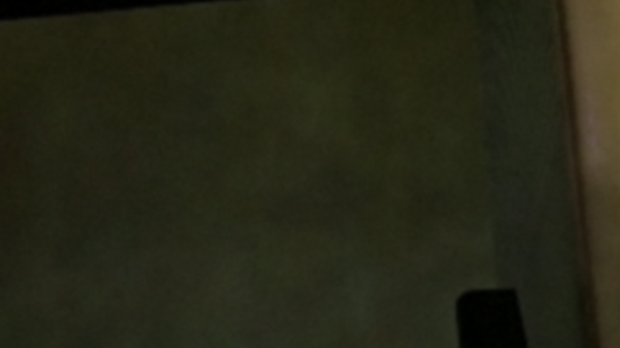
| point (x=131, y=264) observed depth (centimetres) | 58.4 |
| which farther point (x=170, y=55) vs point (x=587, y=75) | point (x=170, y=55) |
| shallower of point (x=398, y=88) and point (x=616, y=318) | point (x=616, y=318) |
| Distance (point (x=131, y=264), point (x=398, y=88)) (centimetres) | 13.0 |
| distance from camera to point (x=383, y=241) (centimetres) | 56.9 |
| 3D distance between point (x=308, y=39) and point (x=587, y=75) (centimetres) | 43.9 |
